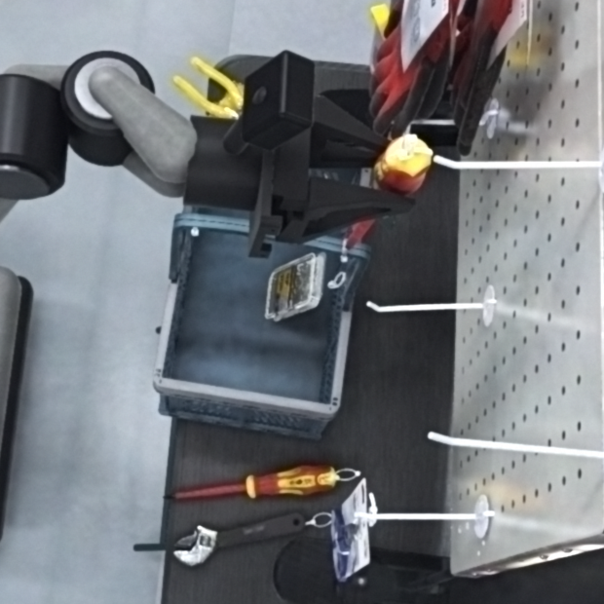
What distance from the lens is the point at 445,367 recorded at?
4.340ft

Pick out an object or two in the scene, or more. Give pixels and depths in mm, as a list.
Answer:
- adjustable wrench (201, 547): 1223 mm
- yellow handled pliers (229, 110): 1385 mm
- flat package (352, 545): 1013 mm
- small clear pack (305, 273): 1258 mm

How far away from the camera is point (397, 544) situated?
1253mm

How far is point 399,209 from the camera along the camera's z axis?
701 millimetres

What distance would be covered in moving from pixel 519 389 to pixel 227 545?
53.1 centimetres

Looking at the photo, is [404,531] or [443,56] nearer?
[443,56]

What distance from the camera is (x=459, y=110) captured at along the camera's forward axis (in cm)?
91.0

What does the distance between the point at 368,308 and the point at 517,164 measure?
0.687 m

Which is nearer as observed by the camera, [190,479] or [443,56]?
[443,56]

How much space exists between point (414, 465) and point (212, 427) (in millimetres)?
242

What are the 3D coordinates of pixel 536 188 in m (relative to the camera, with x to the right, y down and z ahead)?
(0.172, -0.083, 0.812)

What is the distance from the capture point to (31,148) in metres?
0.640

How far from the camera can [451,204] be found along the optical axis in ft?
4.559

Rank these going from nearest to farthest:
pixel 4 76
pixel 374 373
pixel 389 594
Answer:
pixel 4 76 < pixel 389 594 < pixel 374 373

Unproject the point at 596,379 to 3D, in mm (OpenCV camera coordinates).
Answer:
(172, 46, 644)

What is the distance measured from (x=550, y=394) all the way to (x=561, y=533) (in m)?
0.096

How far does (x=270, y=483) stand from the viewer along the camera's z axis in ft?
4.063

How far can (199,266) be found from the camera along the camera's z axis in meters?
1.331
